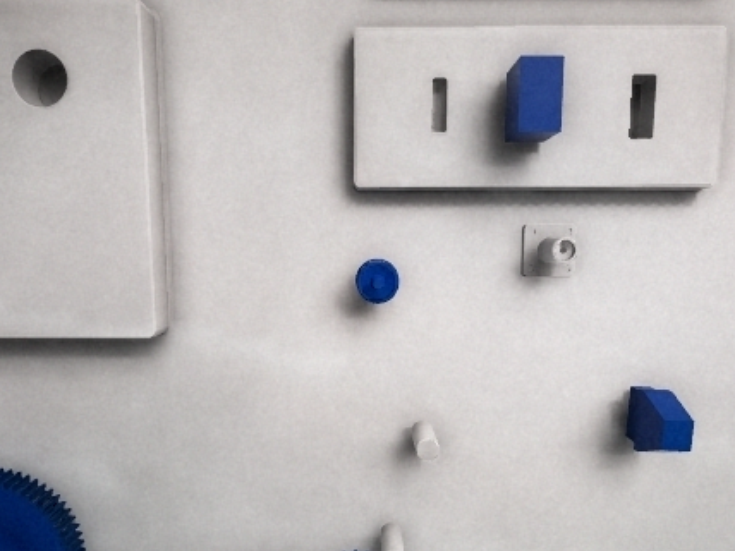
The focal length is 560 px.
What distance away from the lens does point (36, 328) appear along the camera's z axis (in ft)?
0.585

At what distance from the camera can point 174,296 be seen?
0.192 m

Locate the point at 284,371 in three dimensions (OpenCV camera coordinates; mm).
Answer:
(-29, 34, 193)

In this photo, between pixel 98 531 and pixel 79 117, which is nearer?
pixel 79 117

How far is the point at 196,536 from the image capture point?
196 mm

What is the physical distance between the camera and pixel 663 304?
7.54 inches

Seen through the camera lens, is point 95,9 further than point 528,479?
No

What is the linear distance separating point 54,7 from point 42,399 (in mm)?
127

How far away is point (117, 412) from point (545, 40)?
189 mm

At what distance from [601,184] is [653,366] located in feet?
0.219

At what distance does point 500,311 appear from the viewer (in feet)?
0.629

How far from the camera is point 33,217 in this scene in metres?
0.177

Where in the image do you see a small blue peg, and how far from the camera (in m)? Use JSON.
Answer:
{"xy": [376, 275], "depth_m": 0.177}

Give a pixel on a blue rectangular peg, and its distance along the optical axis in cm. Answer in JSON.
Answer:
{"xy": [541, 100], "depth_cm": 16.4}

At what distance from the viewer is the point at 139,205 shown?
6.95 inches

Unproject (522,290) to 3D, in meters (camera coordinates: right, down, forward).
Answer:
(0.054, 0.006, 0.191)

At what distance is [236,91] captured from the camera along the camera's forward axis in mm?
188

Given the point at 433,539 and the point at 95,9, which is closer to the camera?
the point at 95,9

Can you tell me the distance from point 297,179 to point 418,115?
44 mm
